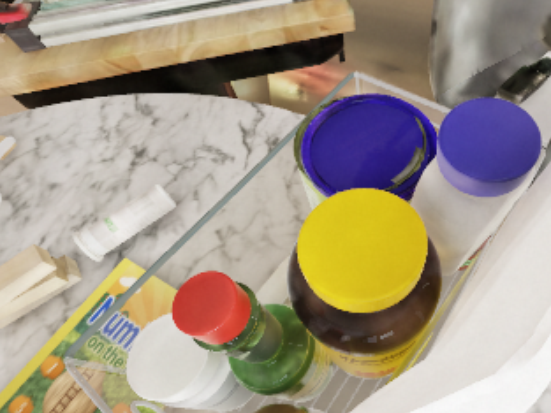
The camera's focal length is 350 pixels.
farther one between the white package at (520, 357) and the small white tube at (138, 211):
The small white tube.
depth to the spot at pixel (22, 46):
70.4 cm.
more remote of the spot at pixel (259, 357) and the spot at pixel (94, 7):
The spot at pixel (94, 7).
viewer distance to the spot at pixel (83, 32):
68.3 cm.
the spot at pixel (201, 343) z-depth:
13.7 cm.
